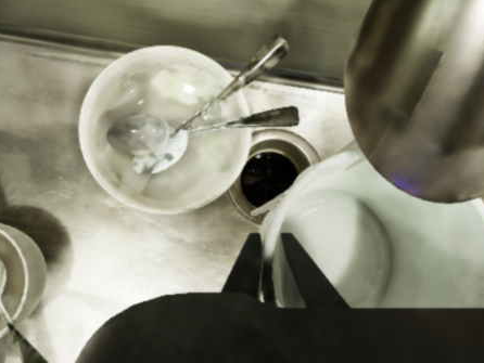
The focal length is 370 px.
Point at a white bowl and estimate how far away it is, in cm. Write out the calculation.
Pixel: (190, 160)
Edge pixels: (79, 130), (251, 130)
Size in pixels = 251 − 79 = 172 px
True size ≈ 16.7 cm
Depth = focal length × true size ÷ size in pixels = 370 × 16.7 ÷ 172 = 35.9 cm
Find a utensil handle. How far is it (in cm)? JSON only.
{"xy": [28, 355], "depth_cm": 26.9}
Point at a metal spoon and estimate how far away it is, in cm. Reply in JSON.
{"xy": [274, 55], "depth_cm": 34.6}
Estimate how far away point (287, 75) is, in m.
0.433
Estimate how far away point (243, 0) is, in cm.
32.1
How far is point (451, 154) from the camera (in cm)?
7.8
